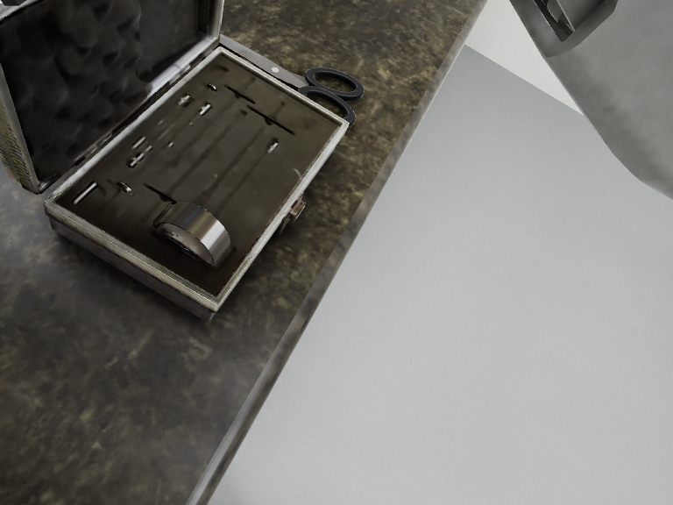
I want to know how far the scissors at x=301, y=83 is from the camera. The depth is 0.490 metres.
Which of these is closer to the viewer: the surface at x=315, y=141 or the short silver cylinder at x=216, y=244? The short silver cylinder at x=216, y=244 is nearer.
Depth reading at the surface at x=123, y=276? 0.353 metres from the camera.
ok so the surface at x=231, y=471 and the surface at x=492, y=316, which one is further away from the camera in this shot The surface at x=492, y=316 is more distant.
